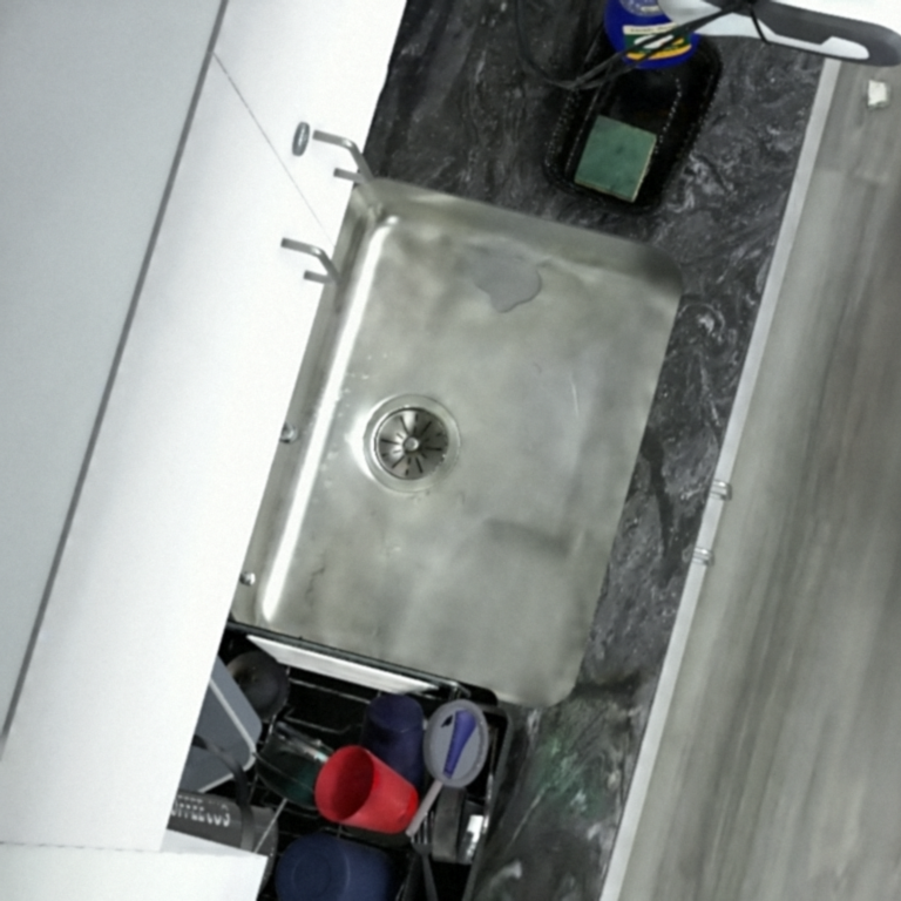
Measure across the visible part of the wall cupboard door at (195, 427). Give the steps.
Physical size ≈ 47.1 cm
Edges: (70, 845), (277, 157)
Apparent size = sqrt((277 - 70)^2 + (845 - 157)^2) = 718 px
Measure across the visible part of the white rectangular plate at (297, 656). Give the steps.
Physical size ≈ 17.5 cm
Edges: (261, 648), (420, 690)
Apparent size = sqrt((420 - 261)^2 + (690 - 648)^2) = 164 px
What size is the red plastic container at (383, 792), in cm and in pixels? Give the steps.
Physical size ≈ 10.3 cm
Edges: (317, 778), (417, 799)
Apparent size = sqrt((417 - 317)^2 + (799 - 778)^2) = 102 px
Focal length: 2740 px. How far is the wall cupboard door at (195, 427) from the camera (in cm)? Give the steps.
Depth = focal length * physical size / apparent size = 2740 * 47.1 / 718 = 179.7 cm
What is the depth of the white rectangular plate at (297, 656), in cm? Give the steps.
Depth = focal length * physical size / apparent size = 2740 * 17.5 / 164 = 292.4 cm
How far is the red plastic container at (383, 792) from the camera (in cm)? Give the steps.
Depth = focal length * physical size / apparent size = 2740 * 10.3 / 102 = 276.7 cm
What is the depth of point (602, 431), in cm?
316.3
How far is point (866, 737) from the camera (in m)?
3.815
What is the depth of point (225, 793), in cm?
296.1
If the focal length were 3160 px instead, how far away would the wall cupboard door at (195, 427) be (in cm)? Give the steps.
Depth = focal length * physical size / apparent size = 3160 * 47.1 / 718 = 207.3 cm
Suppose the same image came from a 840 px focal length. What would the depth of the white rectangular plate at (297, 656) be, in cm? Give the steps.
Depth = focal length * physical size / apparent size = 840 * 17.5 / 164 = 89.6 cm
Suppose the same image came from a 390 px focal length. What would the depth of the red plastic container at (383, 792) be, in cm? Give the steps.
Depth = focal length * physical size / apparent size = 390 * 10.3 / 102 = 39.4 cm
